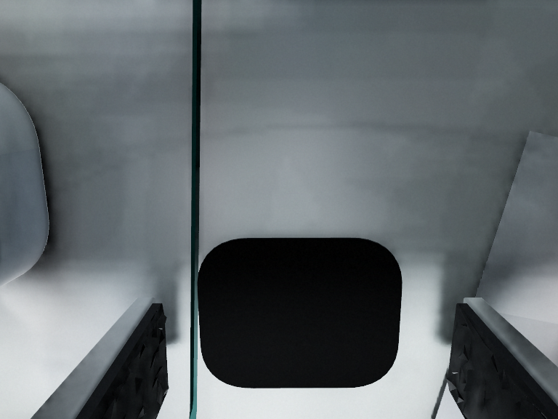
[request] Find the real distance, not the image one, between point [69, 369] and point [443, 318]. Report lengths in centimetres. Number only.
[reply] 10.1
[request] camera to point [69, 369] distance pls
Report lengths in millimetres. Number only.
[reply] 121
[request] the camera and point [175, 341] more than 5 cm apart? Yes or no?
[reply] yes
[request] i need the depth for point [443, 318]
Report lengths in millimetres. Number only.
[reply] 116
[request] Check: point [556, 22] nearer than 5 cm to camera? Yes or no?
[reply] no
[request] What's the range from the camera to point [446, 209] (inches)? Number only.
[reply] 4.3
